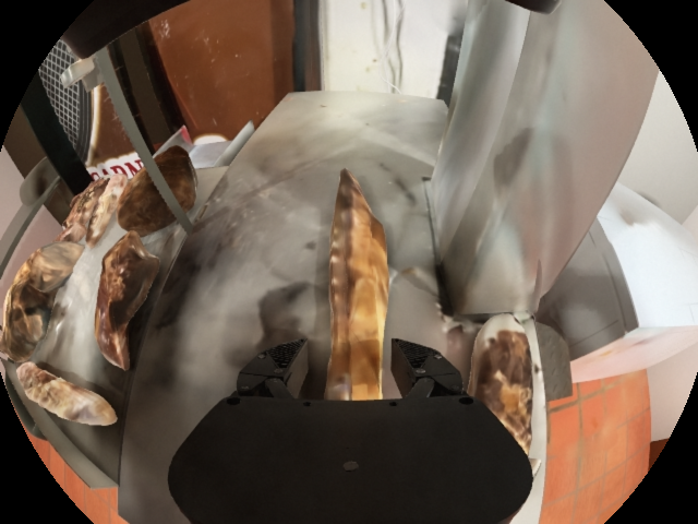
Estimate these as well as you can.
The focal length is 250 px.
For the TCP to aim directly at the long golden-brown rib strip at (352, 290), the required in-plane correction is 0.3 cm to the left and 4.6 cm up.
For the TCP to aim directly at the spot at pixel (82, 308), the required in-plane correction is 38.7 cm to the left and 0.3 cm up.
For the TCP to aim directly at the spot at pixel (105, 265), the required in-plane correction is 29.2 cm to the left and 6.5 cm up.
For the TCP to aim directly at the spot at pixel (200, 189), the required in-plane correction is 23.3 cm to the left and 18.3 cm up.
